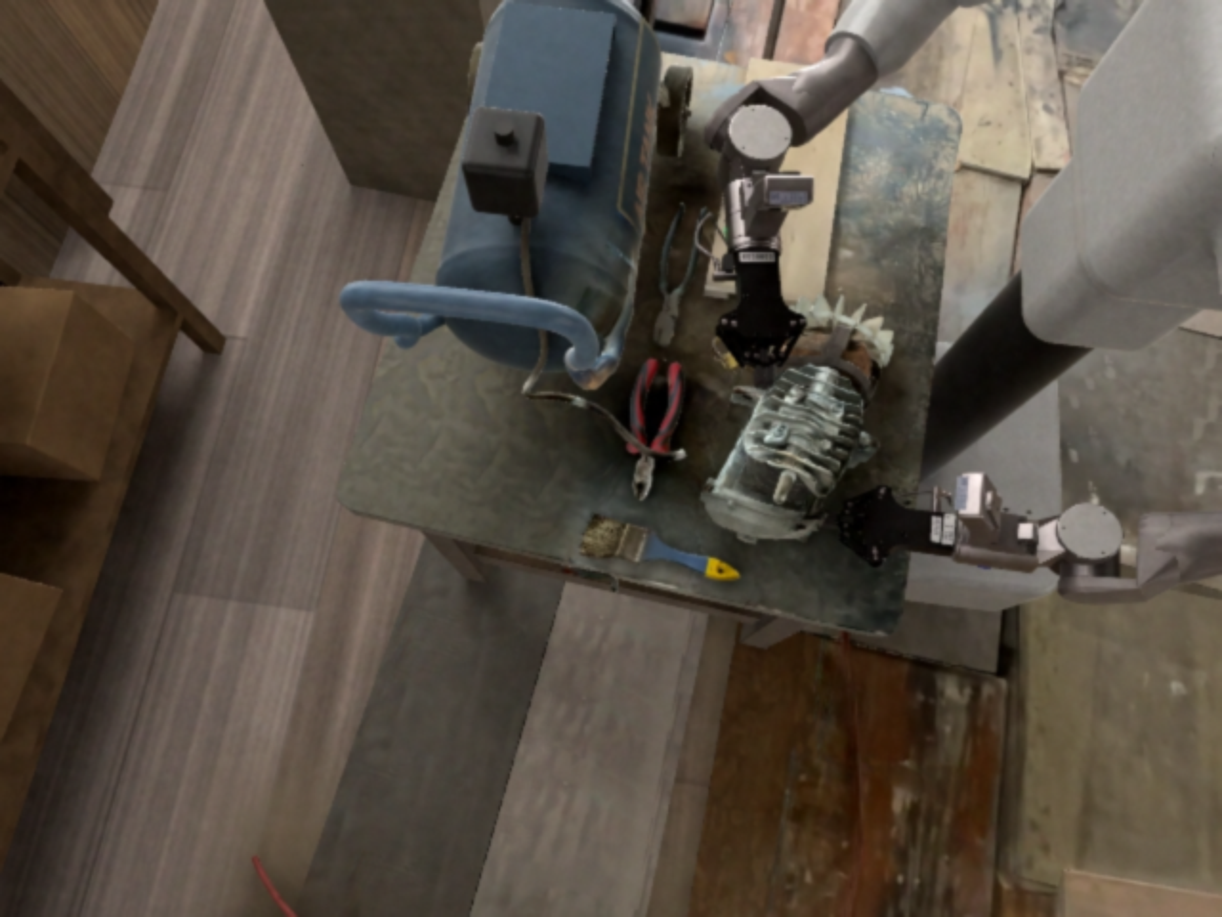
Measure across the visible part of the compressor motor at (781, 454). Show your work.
Physical size: about 31.0 cm
Endpoints: (731, 529), (874, 317)
Size in pixels = sqrt((874 - 731)^2 + (529 - 317)^2) = 256 px
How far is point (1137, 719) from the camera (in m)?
1.673
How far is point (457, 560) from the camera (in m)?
1.514
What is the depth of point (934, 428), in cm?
129.3
